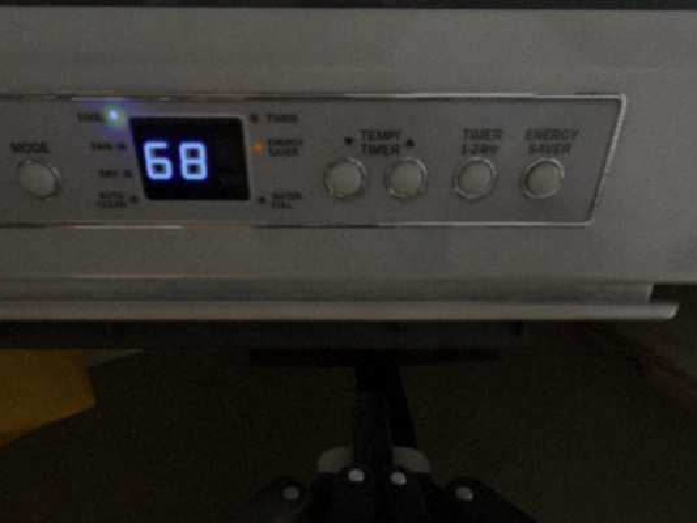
depth reading for pixel (501, 371) ... 108.4cm.
nearer item, pixel (148, 115) vs pixel (241, 417) ... Pixel (148, 115).
distance camera to pixel (662, 421) ... 112.0cm.
